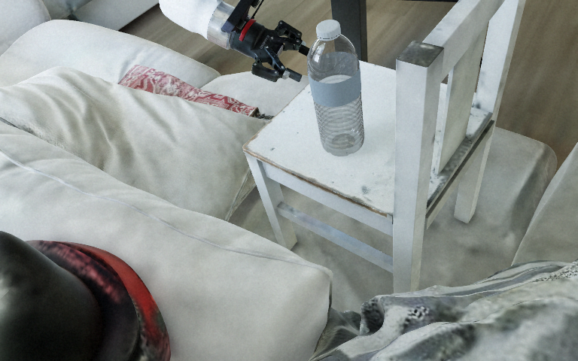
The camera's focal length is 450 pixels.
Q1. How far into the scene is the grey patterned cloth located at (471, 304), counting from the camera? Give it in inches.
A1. That's 15.8 inches.

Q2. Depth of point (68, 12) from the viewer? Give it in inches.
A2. Somewhere near 83.9 inches.

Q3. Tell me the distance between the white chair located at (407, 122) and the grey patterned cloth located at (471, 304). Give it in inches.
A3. Best guess: 6.9 inches.

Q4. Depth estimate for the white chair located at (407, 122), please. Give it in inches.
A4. Roughly 16.4 inches.

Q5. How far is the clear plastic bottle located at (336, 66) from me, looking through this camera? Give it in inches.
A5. Its depth is about 20.7 inches.

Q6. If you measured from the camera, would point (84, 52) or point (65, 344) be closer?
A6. Point (65, 344).

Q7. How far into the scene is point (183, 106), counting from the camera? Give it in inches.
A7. 37.1 inches, roughly.

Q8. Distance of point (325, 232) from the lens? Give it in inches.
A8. 29.1 inches or so.

